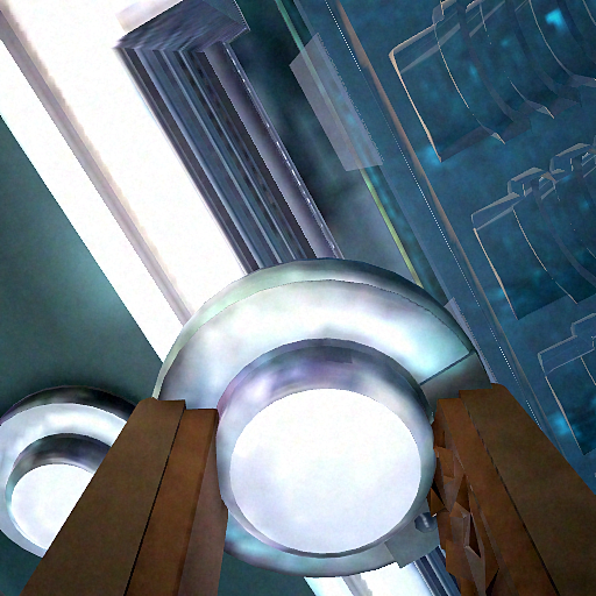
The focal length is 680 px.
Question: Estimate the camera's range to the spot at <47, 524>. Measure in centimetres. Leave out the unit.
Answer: 10.9

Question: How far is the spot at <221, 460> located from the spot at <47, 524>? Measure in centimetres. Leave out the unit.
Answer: 6.5

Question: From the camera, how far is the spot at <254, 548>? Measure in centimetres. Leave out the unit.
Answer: 6.8

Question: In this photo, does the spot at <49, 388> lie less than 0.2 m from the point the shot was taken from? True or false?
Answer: True.

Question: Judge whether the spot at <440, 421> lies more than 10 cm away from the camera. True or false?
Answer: False.

